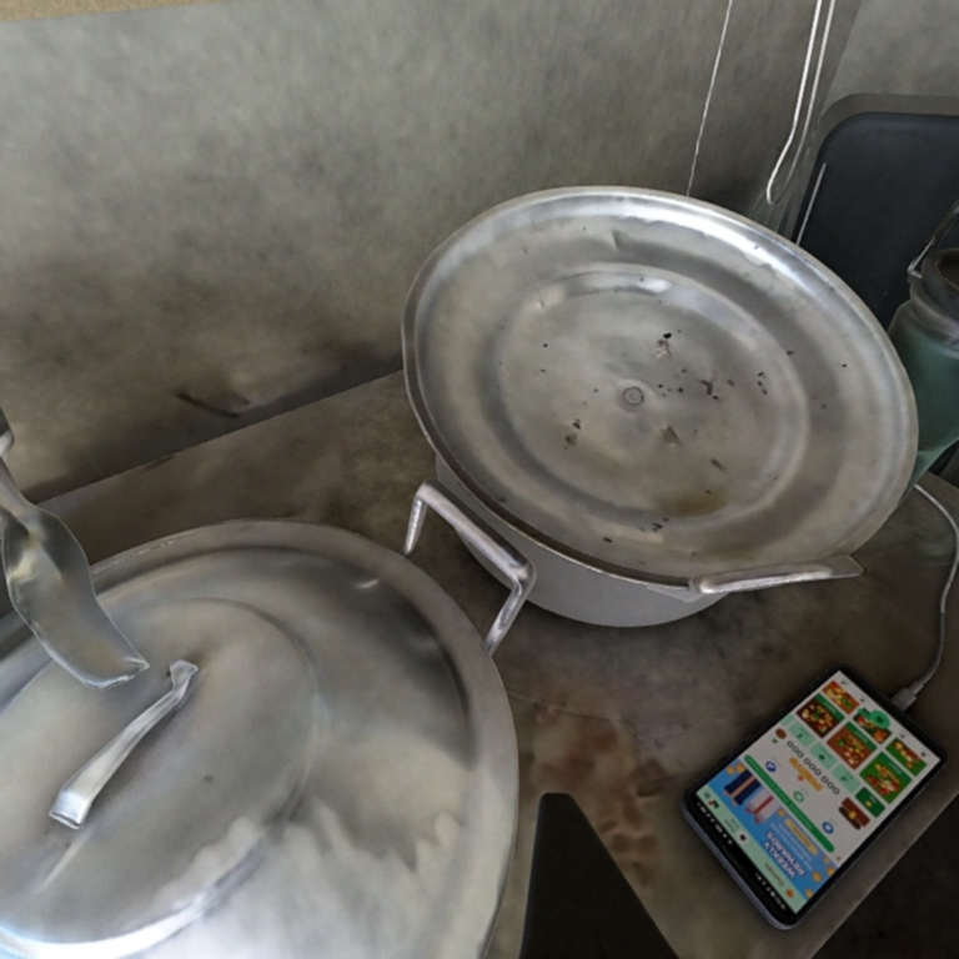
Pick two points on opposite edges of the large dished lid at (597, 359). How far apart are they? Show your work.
Real size ≈ 33.1 cm
Edges: (419, 270), (895, 508)
Size in pixels = √((895 - 419)² + (508 - 270)²) = 532 px
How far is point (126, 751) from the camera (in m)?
0.19
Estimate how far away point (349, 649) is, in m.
0.25
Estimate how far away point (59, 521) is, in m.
0.25
